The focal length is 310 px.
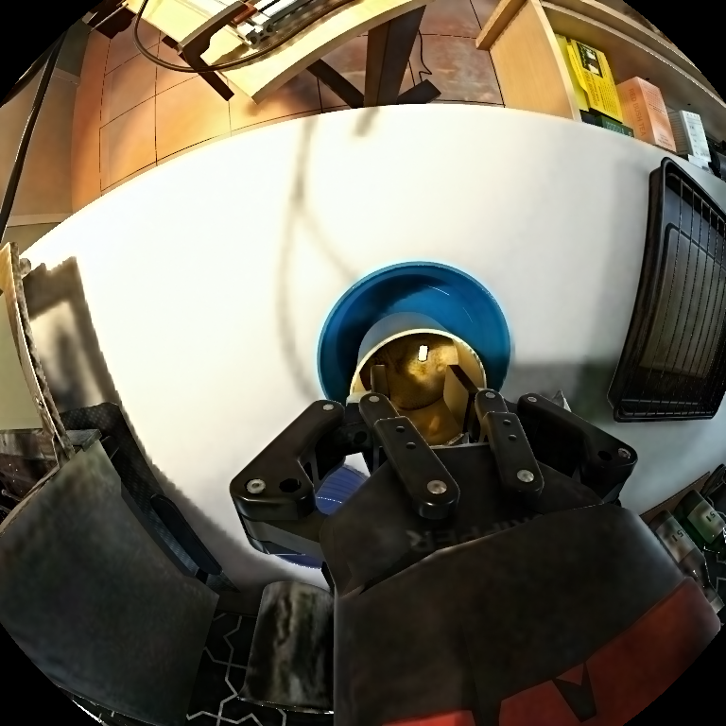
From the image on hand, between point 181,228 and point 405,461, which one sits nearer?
point 405,461

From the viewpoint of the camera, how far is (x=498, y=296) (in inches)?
8.02

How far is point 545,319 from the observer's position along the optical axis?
210 millimetres

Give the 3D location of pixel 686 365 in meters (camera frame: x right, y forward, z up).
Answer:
(0.390, 0.222, -0.003)

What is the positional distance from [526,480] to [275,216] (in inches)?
7.85

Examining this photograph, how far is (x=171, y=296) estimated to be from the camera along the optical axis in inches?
7.89

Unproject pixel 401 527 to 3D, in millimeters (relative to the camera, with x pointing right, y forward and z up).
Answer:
(9, 65, -39)

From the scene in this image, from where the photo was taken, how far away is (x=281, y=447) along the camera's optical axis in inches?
3.60

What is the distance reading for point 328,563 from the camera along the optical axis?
0.059m

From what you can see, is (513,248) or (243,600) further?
(243,600)

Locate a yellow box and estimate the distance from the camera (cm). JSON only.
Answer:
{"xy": [596, 109], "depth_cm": 22.7}

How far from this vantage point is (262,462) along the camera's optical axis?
0.085m

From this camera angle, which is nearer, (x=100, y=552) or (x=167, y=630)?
(x=100, y=552)

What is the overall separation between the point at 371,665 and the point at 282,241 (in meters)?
0.211

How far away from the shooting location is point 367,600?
4.0 cm

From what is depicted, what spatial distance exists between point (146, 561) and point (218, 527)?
100mm

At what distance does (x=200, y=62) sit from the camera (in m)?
0.221

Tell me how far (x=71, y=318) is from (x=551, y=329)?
0.436 meters
